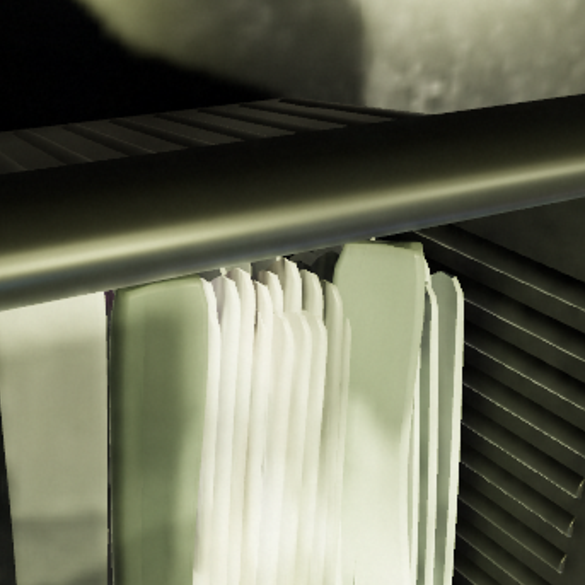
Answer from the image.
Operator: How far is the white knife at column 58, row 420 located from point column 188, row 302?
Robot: 20 mm
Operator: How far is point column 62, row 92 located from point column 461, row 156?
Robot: 74 mm
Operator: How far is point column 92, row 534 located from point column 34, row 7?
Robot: 70 mm
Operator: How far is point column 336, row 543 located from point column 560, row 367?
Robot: 42 mm
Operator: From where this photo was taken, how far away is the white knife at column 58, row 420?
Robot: 94 mm
